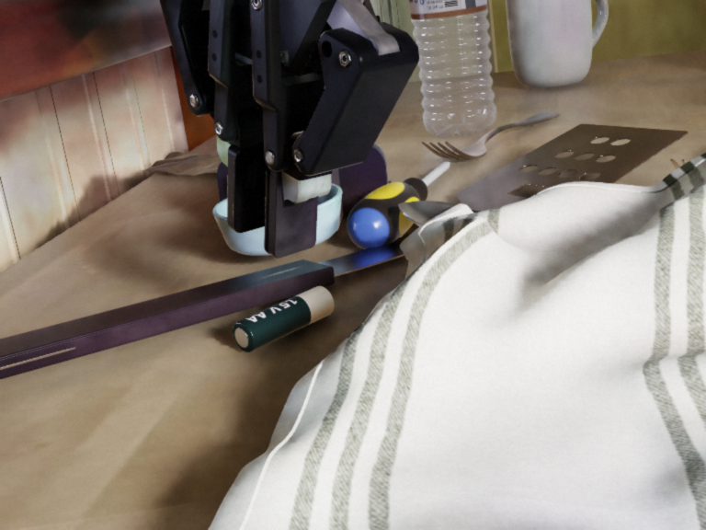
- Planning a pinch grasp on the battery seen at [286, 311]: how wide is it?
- 1.4 cm
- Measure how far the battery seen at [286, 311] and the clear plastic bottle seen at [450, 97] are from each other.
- 41.2 cm
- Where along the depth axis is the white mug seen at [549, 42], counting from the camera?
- 96.5 cm
